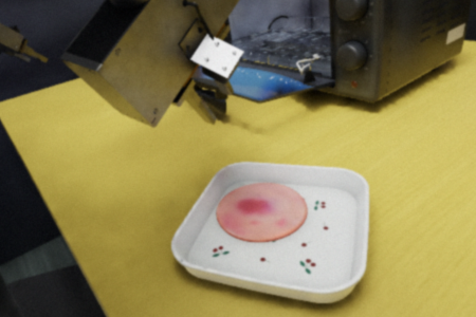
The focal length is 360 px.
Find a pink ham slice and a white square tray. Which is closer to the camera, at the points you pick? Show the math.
Pink ham slice: pixel (253, 208), depth ≈ 33.6 cm
White square tray: pixel (204, 252), depth ≈ 30.0 cm
Compare the depths: 30.0 < 33.6
Closer: white square tray
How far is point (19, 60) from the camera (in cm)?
131.3
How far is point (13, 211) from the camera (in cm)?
143.2
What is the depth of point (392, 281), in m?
0.25
